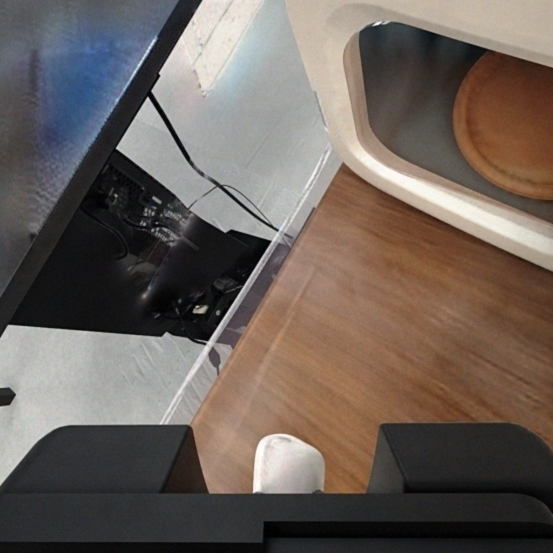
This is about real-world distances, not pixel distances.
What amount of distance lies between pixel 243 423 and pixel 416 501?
8.17 inches

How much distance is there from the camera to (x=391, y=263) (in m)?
0.222

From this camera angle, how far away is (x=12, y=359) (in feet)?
3.888

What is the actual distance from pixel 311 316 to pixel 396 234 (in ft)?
0.230

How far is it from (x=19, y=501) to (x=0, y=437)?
1.440 meters

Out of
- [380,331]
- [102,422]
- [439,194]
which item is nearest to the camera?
[439,194]

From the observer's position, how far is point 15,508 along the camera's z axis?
37 millimetres

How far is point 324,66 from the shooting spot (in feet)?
0.480

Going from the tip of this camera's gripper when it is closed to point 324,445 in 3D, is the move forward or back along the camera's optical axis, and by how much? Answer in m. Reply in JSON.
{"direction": "forward", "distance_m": 0.069}

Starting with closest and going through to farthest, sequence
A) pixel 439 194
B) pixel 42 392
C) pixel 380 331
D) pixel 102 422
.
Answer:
pixel 439 194 < pixel 380 331 < pixel 102 422 < pixel 42 392

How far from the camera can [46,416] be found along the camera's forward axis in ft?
3.617

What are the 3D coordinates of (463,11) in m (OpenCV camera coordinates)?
(0.045, -0.063, 0.090)

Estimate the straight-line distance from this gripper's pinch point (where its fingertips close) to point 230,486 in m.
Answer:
0.095

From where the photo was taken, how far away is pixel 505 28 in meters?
0.088

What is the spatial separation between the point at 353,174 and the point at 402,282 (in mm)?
75

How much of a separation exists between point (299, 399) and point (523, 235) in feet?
0.477

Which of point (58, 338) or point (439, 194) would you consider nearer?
point (439, 194)

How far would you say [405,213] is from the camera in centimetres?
22.5

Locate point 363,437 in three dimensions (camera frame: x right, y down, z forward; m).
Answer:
(0.048, 0.089, 0.208)

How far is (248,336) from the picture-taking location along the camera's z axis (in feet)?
0.788

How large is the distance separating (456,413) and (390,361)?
4.1 cm

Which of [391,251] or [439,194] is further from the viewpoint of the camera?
[391,251]

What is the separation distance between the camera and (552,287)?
0.195 m

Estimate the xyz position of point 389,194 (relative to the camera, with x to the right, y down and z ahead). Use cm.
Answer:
(6.7, -4.9, 22.5)

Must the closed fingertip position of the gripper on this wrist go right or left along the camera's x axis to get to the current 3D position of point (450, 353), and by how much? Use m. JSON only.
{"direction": "right", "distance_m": 0.089}

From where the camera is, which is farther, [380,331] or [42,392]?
[42,392]

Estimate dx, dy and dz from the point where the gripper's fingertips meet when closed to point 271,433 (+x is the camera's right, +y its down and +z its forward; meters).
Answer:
(-0.007, 0.008, 0.079)
